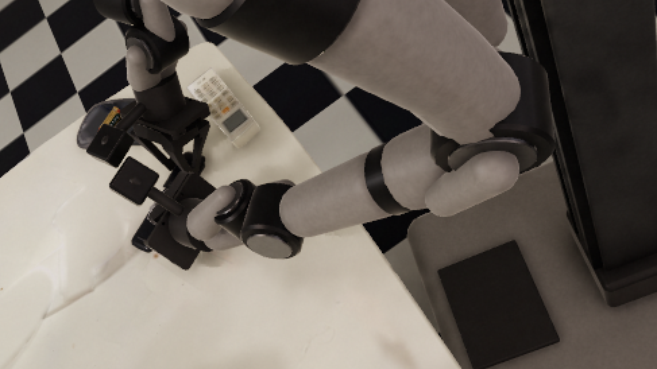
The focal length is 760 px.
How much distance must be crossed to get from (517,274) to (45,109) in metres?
1.69

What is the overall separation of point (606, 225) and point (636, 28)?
0.39m

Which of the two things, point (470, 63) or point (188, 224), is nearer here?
point (470, 63)

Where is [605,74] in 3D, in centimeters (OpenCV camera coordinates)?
(28.3, -11.3, 79.0)

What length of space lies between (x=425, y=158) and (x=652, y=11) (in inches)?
11.60

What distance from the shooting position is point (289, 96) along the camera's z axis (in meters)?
2.02

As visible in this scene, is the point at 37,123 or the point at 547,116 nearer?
the point at 547,116

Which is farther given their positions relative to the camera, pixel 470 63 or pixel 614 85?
pixel 614 85

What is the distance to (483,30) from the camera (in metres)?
0.65

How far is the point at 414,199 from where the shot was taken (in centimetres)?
63.2

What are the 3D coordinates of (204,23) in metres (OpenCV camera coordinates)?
(-0.066, -0.085, 0.400)

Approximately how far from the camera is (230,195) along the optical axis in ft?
2.61

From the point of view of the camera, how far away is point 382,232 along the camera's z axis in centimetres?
171.5

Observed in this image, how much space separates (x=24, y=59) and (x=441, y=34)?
2427 mm

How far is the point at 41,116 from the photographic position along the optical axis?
2395mm

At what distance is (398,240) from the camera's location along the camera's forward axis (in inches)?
66.53

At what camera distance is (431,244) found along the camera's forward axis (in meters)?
1.42
